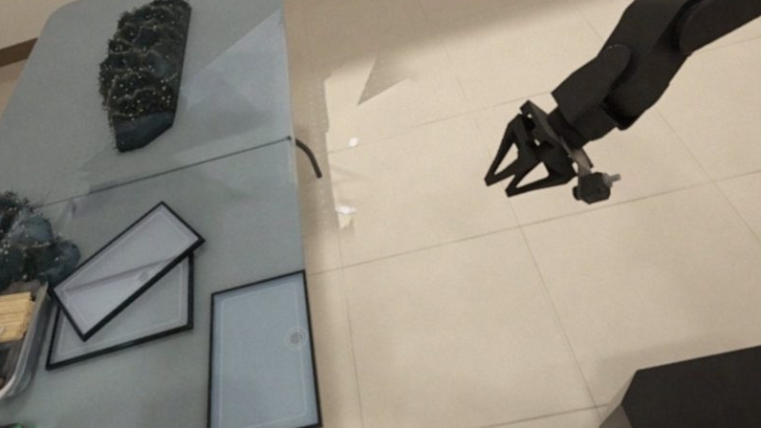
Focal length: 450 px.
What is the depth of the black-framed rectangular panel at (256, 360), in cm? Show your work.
Actual size: about 15.4 cm
Edge pixels: (208, 366), (316, 354)
Size in pixels = sqrt((316 - 208)^2 + (366 - 354)^2) = 109 px
Distance from the camera = focal length * actual size / size in pixels = 450 * 15.4 / 109 = 63.6 cm
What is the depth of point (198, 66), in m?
1.06
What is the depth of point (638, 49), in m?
0.45
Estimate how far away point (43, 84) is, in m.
1.18
